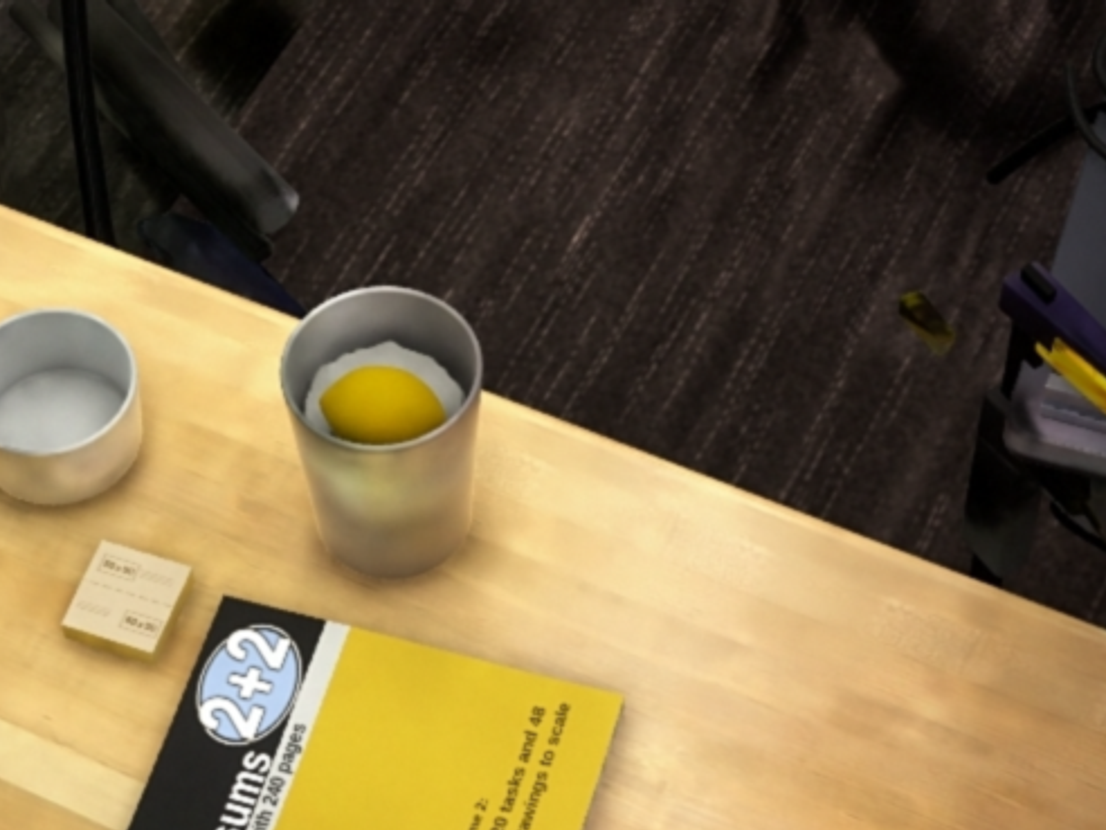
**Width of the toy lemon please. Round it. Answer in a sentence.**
To grasp the toy lemon, the gripper must open about 3 cm.

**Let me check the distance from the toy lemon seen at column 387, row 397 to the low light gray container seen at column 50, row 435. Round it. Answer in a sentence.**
The distance separating the toy lemon seen at column 387, row 397 and the low light gray container seen at column 50, row 435 is roughly 23 cm.

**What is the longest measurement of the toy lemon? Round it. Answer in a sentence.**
The length of the toy lemon is about 5 cm.

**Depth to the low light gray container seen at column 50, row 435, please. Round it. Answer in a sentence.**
In camera coordinates, the low light gray container seen at column 50, row 435 has a depth of 148 cm.

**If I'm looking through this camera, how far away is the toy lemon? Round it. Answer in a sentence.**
The toy lemon lies at roughly 132 cm from the camera.

